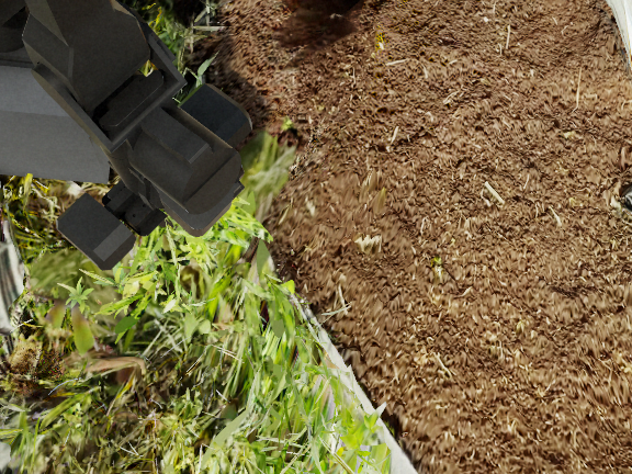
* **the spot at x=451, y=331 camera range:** 79.3 cm
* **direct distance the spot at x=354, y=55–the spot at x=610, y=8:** 29.0 cm
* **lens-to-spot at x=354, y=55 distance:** 84.9 cm
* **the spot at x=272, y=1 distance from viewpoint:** 86.2 cm
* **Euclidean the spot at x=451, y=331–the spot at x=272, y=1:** 38.6 cm
